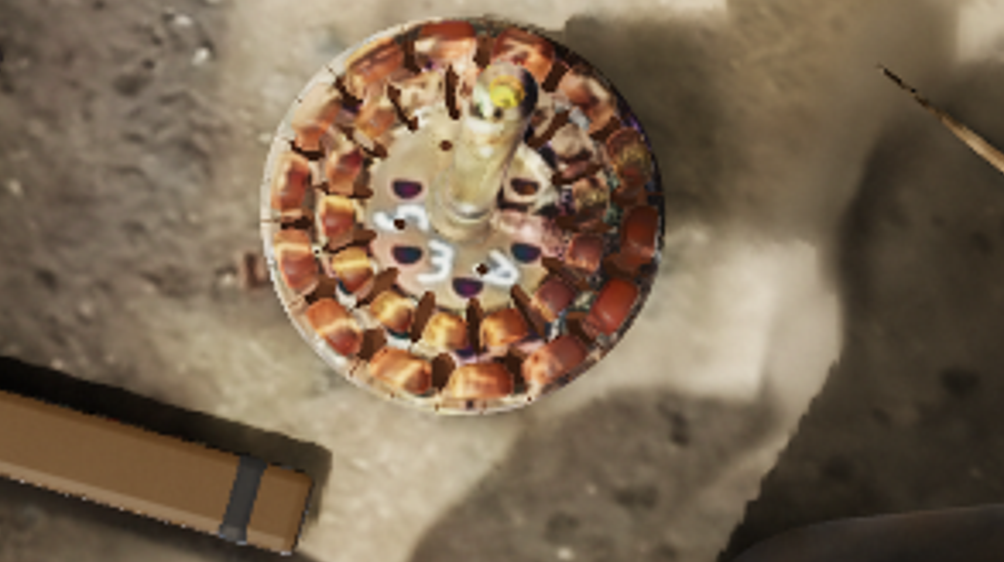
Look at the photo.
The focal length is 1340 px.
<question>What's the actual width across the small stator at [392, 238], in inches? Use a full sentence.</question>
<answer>For the small stator at [392, 238], the width is 5.2 inches.</answer>
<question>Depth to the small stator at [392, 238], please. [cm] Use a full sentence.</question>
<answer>The small stator at [392, 238] sits 43.5 centimetres from the camera.</answer>
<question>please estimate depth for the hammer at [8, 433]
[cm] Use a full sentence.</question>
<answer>The camera sees the hammer at [8, 433] at a depth of 41.1 centimetres.</answer>
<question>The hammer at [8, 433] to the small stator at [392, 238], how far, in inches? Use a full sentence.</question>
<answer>Taking depth into account, the hammer at [8, 433] and the small stator at [392, 238] are 5.3 inches apart.</answer>
